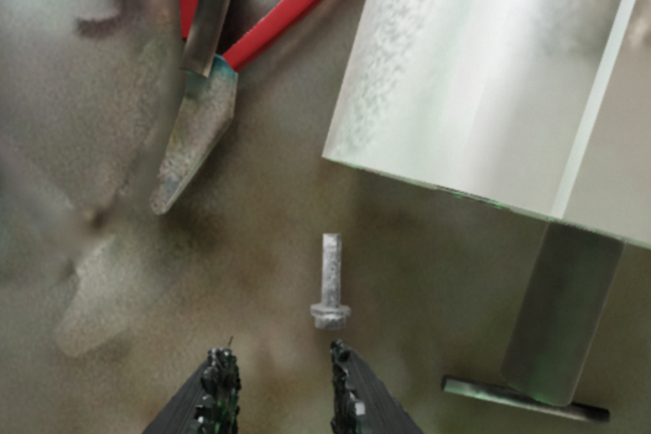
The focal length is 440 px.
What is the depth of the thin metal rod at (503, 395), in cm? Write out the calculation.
Actual size ≈ 5.9 cm
Opposite edges: (441, 382), (610, 418)
Size in the image = √((610 - 441)² + (418 - 382)²) = 173 px
Distance = focal length × actual size / size in the image = 440 × 5.9 / 173 = 15.0 cm
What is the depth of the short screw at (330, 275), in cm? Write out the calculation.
Actual size ≈ 2.9 cm
Opposite edges: (330, 234), (330, 330)
Size in the image = 330 - 234 = 96 px
Distance = focal length × actual size / size in the image = 440 × 2.9 / 96 = 13.3 cm
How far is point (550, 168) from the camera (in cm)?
6.0
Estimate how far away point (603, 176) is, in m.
0.06
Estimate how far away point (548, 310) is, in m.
0.10
